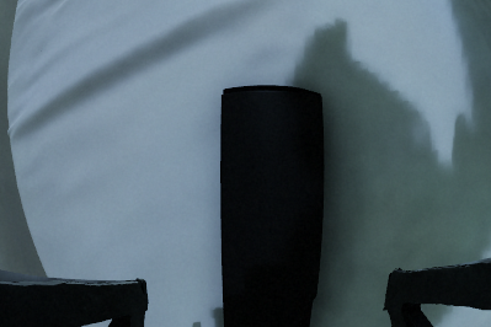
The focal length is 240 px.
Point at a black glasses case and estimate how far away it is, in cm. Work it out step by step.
Location: (291, 198)
Endpoints: (220, 228), (322, 228)
Apparent span = 322 − 220 = 102 px
True span ≈ 5.0 cm
Distance from the camera = focal length × true span ÷ apparent span = 240 × 5.0 ÷ 102 = 11.8 cm
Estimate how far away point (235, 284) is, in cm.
11.1
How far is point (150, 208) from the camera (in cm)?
14.5
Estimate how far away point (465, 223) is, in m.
0.119
